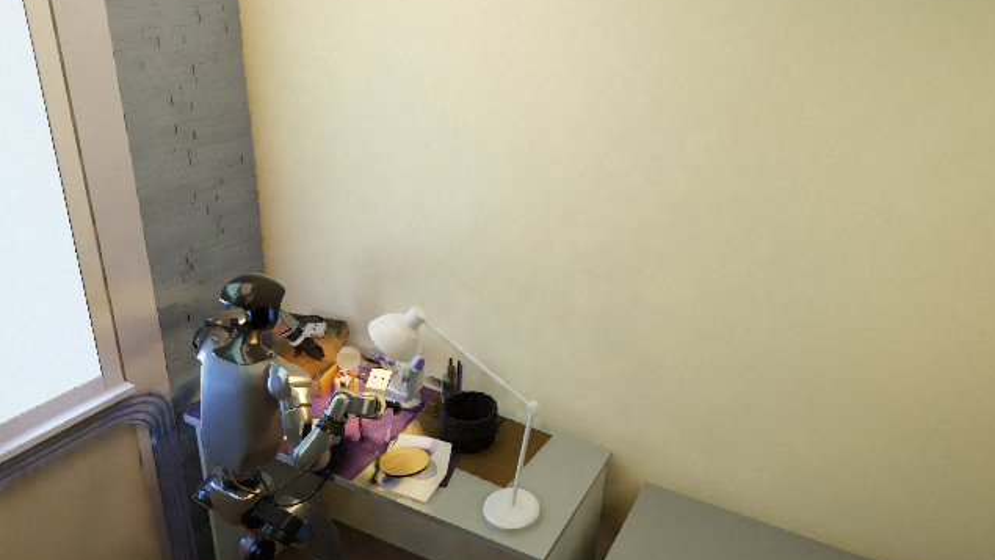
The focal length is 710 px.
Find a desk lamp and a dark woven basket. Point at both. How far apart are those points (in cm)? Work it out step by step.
Desk lamp: pixel (505, 515), depth ~ 176.9 cm
Dark woven basket: pixel (459, 429), depth ~ 195.3 cm
Offset in the image plane ~ 22.7 cm
Depth offset = 195.3 - 176.9 = 18.4 cm
Total distance = sqrt(offset in the image plane**2 + depth offset**2) = sqrt(22.7**2 + 18.4**2) = 29.2 cm
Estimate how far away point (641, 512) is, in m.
1.90
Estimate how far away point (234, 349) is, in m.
1.69
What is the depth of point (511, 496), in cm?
179.5
